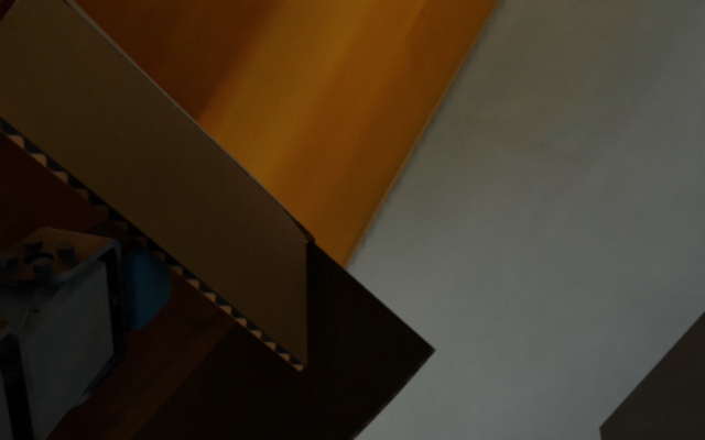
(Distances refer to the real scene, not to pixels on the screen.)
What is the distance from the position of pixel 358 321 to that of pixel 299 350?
0.032 m

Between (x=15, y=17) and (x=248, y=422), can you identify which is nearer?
(x=15, y=17)

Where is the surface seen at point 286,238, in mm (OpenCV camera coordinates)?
(-22, 6, 233)

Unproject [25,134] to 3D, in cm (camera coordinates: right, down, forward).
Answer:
(-7.3, -1.9, 15.2)

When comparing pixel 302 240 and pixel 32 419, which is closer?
pixel 32 419

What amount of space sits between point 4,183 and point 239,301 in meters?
0.274

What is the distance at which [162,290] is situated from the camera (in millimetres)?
185

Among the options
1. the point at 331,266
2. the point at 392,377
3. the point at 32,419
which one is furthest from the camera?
the point at 331,266

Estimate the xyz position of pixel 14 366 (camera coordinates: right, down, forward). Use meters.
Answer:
(-0.064, 0.028, 0.128)

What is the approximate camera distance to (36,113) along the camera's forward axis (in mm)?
159

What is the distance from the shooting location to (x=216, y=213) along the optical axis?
203 mm

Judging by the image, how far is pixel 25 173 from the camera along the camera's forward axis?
40.0 cm

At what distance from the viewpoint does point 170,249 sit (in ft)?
0.572

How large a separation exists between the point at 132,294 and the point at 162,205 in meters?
0.026

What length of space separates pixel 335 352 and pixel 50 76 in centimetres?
12.0

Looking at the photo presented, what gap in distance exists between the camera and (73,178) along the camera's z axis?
15.9 centimetres

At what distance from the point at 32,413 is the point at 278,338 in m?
0.074

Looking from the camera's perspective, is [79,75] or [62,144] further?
[79,75]

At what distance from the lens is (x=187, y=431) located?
236 millimetres

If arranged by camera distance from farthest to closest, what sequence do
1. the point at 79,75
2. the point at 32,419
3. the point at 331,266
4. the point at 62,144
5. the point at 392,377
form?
the point at 331,266 → the point at 392,377 → the point at 79,75 → the point at 62,144 → the point at 32,419

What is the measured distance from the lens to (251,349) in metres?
0.239

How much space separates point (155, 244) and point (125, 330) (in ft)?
0.078

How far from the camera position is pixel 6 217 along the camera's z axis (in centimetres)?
40.4
